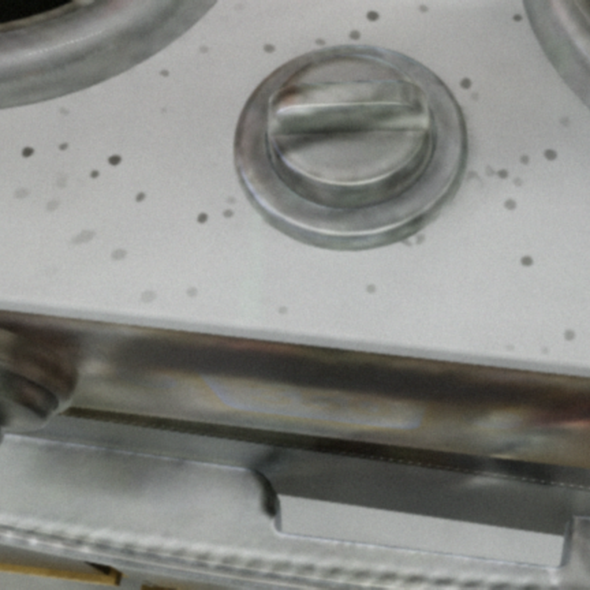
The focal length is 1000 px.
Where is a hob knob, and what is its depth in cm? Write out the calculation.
Pixel: (336, 118)
Endpoints: (268, 131), (431, 131)
Size in the image = 431 − 268 = 163 px
Physical size ≈ 3.5 cm
Depth = focal length × physical size ÷ size in the image = 1000 × 3.5 ÷ 163 = 21.5 cm
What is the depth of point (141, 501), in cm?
32.7
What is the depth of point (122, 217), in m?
0.222
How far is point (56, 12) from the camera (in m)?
0.237
